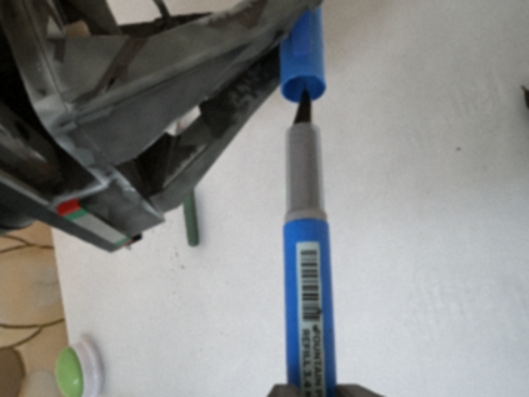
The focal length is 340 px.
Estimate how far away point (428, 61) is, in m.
0.18
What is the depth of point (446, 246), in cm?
17.6
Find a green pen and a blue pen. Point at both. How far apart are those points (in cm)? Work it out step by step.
Green pen: pixel (190, 215), depth: about 30.3 cm
Blue pen: pixel (311, 360), depth: about 7.6 cm
Difference across the image: about 8.8 cm
Depth difference = 30.3 - 7.6 = 22.7 cm
Distance = sqrt(difference across the image^2 + depth difference^2) = sqrt(8.8^2 + 22.7^2) = 24.3 cm
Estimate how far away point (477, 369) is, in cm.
17.0
